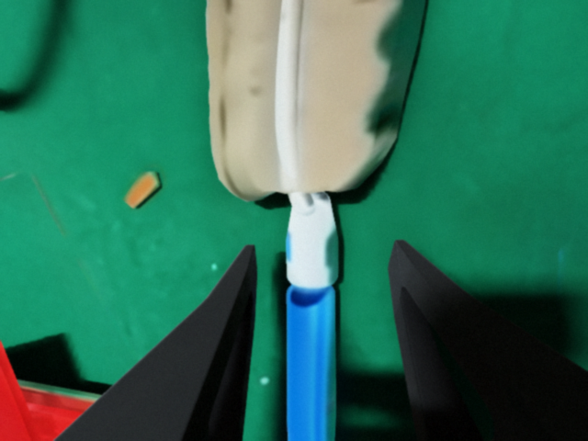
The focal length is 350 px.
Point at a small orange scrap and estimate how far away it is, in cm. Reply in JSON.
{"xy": [141, 187], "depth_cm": 13.5}
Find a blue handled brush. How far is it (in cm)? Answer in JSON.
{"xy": [314, 63], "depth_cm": 10.2}
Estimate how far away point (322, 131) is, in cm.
10.7
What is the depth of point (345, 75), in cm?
10.3
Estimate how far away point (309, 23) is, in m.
0.100
